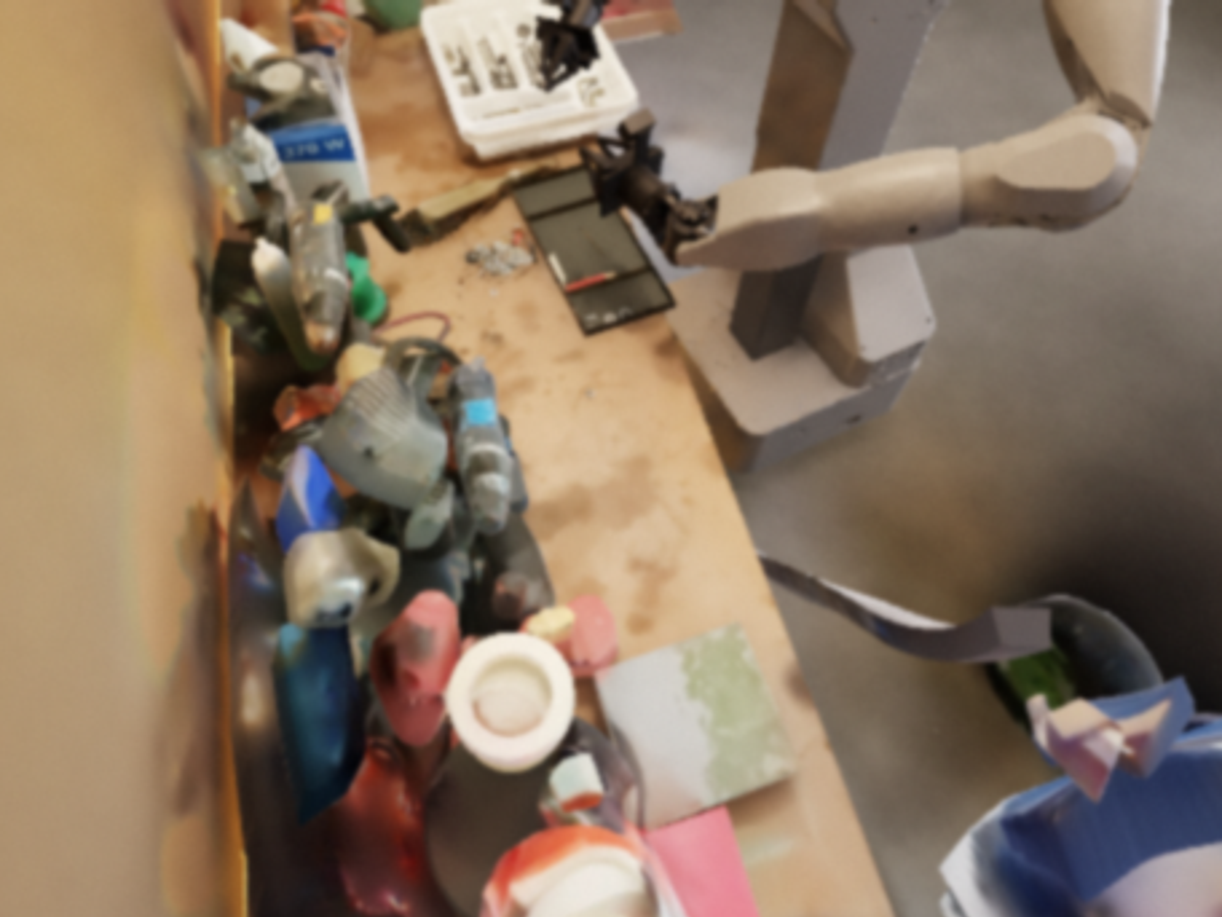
Input: need width of the cream round container
Measure in m.
Output: 0.08 metres
Input: Does the black tray at (550, 205) or the cream round container sit farther from the camera?
Output: the black tray
